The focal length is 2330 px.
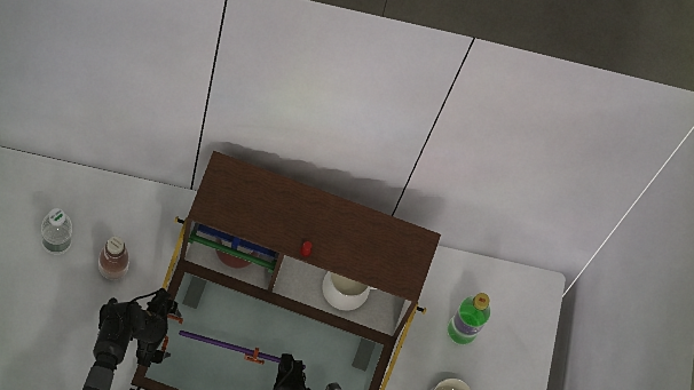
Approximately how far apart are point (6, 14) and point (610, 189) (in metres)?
1.142

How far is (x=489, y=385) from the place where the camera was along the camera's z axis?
468.9cm

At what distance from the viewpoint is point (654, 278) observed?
4041 millimetres

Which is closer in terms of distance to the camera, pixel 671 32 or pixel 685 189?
pixel 685 189

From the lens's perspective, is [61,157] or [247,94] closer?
[247,94]

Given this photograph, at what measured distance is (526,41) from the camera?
18.695 feet

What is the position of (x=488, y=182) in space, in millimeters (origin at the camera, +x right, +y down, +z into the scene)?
(265, -24, 4382)

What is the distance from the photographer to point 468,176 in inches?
172.25

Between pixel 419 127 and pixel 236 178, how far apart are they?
41.1 centimetres

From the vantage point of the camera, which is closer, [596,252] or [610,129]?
[610,129]

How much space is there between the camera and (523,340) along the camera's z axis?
472.8 cm

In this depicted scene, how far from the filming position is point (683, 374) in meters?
3.703

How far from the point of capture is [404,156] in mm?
4344

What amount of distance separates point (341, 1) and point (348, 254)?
140.8 cm

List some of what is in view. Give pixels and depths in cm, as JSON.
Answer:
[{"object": "clear water bottle", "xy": [54, 238], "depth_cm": 455.7}, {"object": "guard bar", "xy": [207, 241], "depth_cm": 450.3}, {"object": "rail", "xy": [221, 343], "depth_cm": 448.8}, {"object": "green soda bottle", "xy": [474, 310], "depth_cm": 451.5}, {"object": "brown drink bottle", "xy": [118, 253], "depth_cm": 452.8}]

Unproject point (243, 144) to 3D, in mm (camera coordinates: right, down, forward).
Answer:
(-197, -96, 4448)

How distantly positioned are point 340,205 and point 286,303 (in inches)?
12.10

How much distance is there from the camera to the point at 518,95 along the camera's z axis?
155.97 inches
